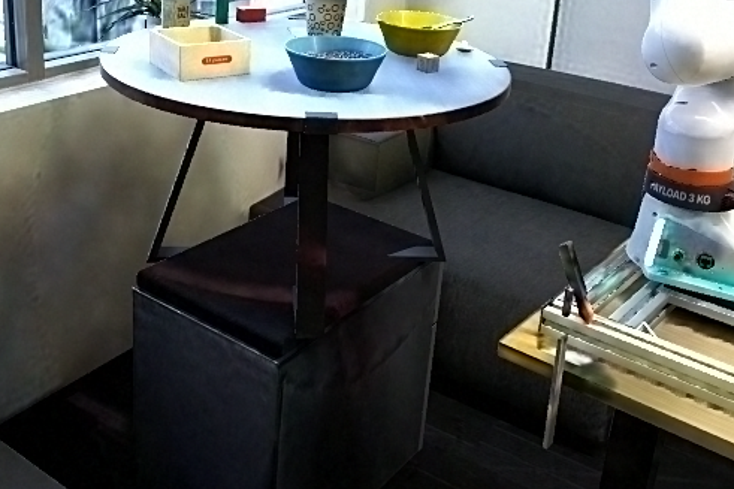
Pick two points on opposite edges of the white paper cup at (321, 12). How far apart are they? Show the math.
True size ~ 7.4 cm
Edge pixels: (306, 12), (345, 12)
Size in the image = 345 - 306 = 39 px
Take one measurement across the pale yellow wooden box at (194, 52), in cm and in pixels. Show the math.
True size ~ 18.3 cm
Edge pixels: (149, 56), (251, 49)
Size in the image = sqrt((251 - 149)**2 + (56 - 49)**2) = 102 px
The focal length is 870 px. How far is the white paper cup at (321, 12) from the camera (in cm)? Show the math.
Distance from the camera = focal length * true size / size in the image = 870 * 7.4 / 39 = 165.1 cm
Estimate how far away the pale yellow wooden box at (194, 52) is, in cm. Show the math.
Distance from the camera = focal length * true size / size in the image = 870 * 18.3 / 102 = 156.1 cm
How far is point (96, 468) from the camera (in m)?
2.01
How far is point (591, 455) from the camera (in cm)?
219.3
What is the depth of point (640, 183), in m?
2.60
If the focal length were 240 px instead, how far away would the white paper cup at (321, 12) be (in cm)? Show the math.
Distance from the camera = focal length * true size / size in the image = 240 * 7.4 / 39 = 45.5 cm
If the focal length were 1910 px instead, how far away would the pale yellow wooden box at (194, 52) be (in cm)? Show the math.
Distance from the camera = focal length * true size / size in the image = 1910 * 18.3 / 102 = 342.7 cm
